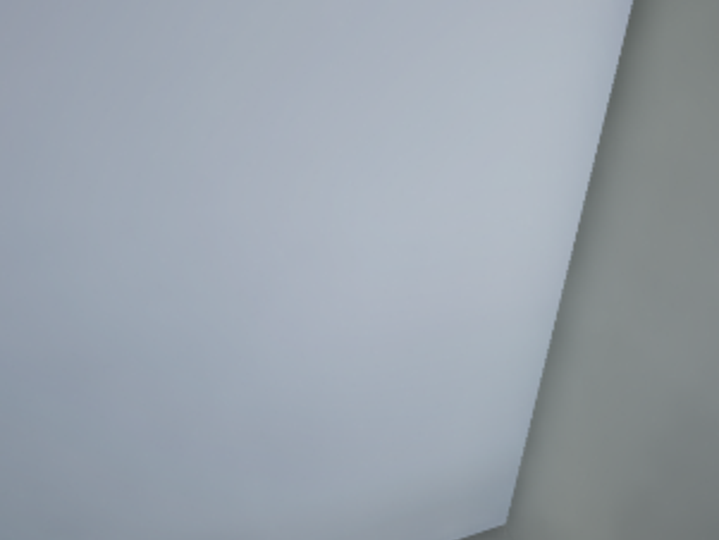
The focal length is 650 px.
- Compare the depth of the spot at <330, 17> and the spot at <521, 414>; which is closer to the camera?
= spot at <330, 17>
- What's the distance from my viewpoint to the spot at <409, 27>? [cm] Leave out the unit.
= 15.6
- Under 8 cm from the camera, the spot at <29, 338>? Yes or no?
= No
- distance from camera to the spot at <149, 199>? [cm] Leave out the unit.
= 16.4
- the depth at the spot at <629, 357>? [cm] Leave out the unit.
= 18.8
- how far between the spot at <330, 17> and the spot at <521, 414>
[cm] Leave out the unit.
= 17.6
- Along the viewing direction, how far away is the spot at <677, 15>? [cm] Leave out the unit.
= 14.9
